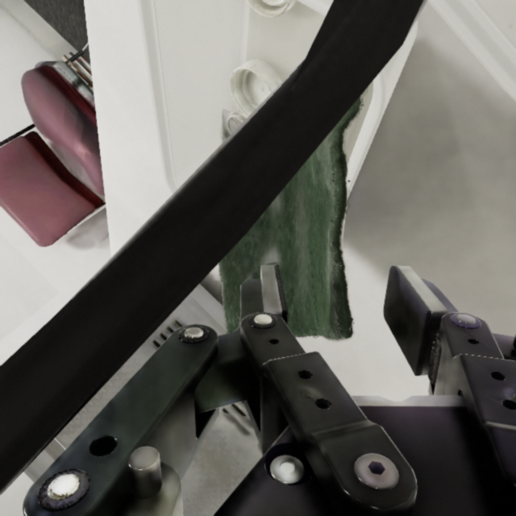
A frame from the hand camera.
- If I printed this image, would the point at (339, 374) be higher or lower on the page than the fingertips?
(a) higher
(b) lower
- b
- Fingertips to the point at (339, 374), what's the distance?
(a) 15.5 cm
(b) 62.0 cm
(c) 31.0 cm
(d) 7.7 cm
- c
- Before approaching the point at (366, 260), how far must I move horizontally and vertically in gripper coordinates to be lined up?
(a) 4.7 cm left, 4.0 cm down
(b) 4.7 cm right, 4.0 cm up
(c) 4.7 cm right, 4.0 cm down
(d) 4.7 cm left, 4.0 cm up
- c
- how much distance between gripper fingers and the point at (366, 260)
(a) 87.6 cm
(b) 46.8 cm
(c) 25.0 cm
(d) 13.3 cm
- d
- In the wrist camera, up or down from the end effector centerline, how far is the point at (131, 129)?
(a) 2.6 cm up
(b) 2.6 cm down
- a
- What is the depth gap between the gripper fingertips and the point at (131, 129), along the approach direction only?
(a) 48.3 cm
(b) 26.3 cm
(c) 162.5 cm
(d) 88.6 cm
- b
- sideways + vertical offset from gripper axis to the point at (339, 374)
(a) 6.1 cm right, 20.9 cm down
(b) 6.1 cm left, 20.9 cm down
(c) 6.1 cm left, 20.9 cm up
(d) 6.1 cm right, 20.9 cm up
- a
